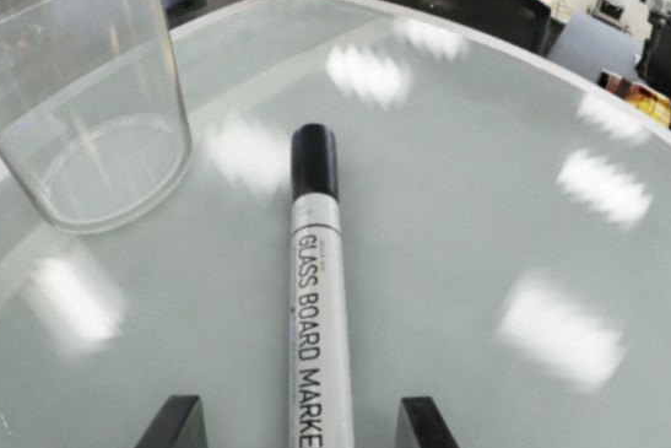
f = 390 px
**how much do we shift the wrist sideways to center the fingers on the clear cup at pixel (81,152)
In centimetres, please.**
left 6.9cm

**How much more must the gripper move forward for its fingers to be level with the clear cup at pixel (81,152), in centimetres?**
3.2cm

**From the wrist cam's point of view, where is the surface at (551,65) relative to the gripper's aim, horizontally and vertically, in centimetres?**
right 17.9cm, then up 15.6cm

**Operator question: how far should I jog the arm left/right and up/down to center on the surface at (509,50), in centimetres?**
right 14.8cm, then up 16.5cm

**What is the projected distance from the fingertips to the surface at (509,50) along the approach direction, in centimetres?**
18.6cm

